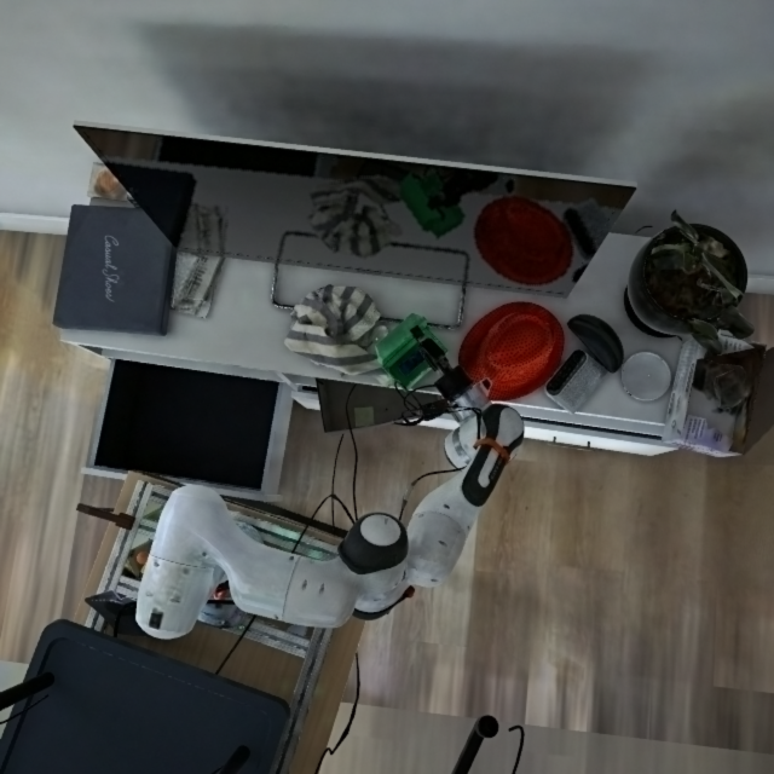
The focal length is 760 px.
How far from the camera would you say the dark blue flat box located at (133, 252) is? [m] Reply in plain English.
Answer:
It's 1.85 m away.
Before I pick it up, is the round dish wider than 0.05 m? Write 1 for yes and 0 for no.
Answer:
1
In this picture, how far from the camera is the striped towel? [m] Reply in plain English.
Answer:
Somewhere near 1.78 m.
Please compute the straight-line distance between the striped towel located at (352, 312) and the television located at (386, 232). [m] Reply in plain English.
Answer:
~0.29 m
